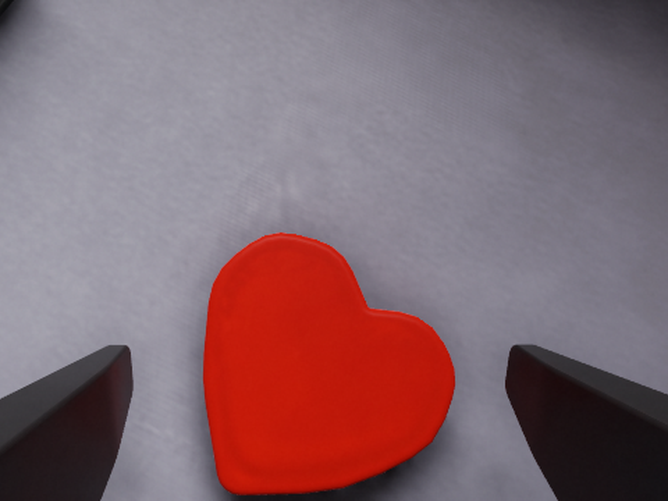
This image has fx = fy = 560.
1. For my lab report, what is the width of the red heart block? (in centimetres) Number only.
5.3
